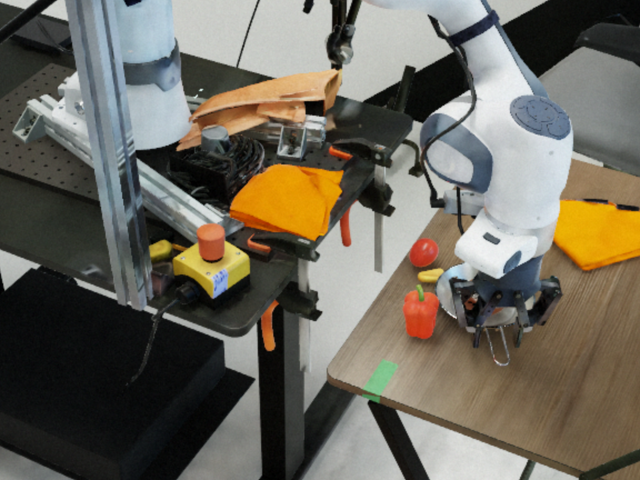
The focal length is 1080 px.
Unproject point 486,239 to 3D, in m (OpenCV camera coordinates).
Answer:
(0.191, -0.001, 1.248)

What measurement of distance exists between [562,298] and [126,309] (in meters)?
1.020

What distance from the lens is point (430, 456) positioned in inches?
86.22

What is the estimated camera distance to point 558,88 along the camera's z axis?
2.463 m

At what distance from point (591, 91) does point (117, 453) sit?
1318mm

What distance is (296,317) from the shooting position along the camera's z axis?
1829mm

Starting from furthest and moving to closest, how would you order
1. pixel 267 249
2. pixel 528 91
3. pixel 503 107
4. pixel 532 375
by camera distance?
pixel 267 249 > pixel 532 375 > pixel 528 91 > pixel 503 107

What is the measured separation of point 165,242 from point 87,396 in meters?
0.585

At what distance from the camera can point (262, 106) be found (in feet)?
5.755

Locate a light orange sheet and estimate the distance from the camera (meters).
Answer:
[327,85], 1.791 meters

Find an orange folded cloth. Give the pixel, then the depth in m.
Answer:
(585,235), 1.598 m

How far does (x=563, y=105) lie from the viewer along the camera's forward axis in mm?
2403

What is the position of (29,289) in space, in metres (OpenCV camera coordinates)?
(-0.604, 0.103, 2.258)

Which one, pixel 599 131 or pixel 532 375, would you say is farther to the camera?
pixel 599 131

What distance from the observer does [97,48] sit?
1.226 meters

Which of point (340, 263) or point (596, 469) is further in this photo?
point (340, 263)

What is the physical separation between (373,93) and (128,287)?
6.329ft

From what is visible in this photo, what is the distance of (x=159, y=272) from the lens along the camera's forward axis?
146.7 centimetres

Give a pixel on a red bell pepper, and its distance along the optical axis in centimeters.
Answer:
(413,307), 140.6 centimeters

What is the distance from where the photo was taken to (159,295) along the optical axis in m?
1.483

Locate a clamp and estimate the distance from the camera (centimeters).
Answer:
(299, 296), 157.1 centimeters

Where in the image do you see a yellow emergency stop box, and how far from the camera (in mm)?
[202,266], 1457 mm
